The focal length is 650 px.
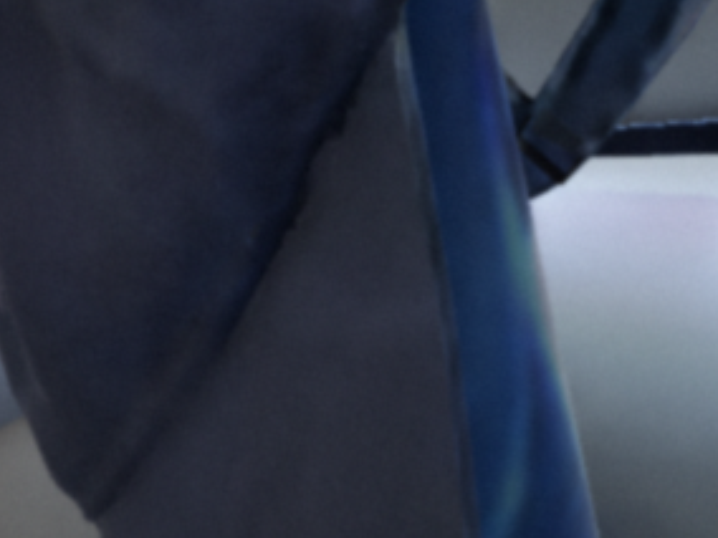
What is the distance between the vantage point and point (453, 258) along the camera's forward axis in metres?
0.12

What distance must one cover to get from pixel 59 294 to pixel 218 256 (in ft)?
0.08

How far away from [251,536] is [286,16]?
5.6cm

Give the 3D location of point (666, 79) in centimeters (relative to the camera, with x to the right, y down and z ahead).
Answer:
(13.0, -8.3, 32.9)

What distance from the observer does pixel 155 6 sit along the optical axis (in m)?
0.07

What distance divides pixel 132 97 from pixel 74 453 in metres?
0.06

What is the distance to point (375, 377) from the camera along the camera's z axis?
66 millimetres

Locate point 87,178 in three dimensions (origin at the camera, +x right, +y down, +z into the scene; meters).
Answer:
(-0.034, -0.011, 0.077)

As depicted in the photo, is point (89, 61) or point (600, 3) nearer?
point (89, 61)

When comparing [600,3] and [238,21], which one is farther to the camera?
[600,3]

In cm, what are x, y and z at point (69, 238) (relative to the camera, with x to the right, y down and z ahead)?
(-3.8, -0.4, 8.1)

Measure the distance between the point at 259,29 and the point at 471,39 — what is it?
61 mm

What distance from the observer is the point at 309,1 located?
0.07 meters

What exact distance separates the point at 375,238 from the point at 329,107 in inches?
0.64

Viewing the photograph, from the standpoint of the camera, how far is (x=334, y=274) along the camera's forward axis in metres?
0.07

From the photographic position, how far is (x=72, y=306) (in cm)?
8.3

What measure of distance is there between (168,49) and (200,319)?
0.03 m

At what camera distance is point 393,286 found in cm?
6.7

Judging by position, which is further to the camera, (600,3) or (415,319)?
(600,3)

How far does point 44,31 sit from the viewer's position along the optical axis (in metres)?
0.08

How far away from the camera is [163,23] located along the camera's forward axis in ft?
0.23
